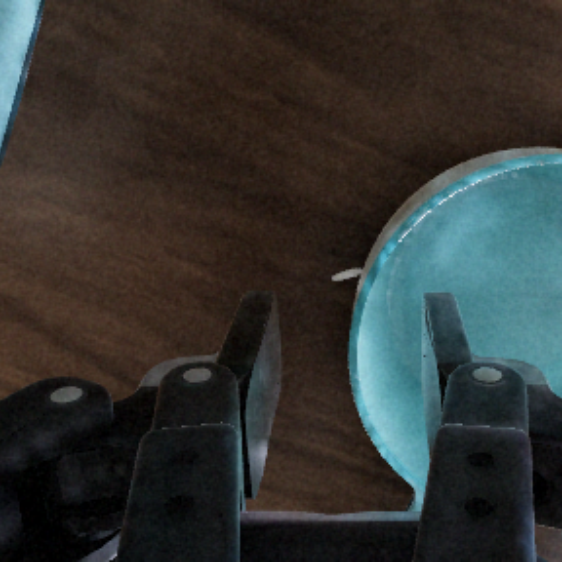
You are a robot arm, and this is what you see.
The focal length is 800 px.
The spot at pixel x=209, y=153 closer than 100mm to the fingertips? Write 1 for yes and 0 for no.
1
Estimate how far the spot at pixel x=73, y=100 sits to the left or right of the gripper tips.
62mm left
How far must you still advance to be level with the spot at pixel x=73, y=100?
25mm
